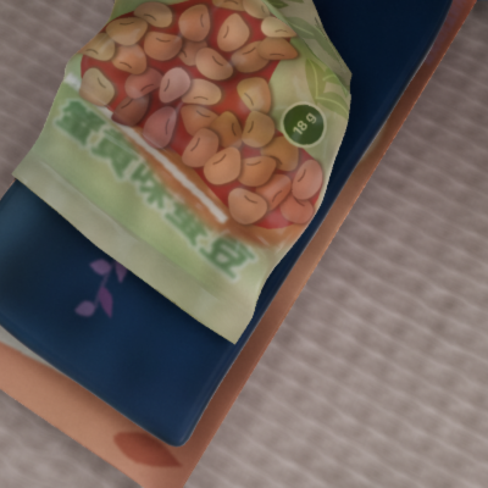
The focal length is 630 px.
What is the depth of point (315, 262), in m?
0.193
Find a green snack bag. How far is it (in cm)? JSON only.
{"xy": [260, 106], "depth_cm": 16.5}
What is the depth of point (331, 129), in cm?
16.5
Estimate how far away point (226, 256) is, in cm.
16.2
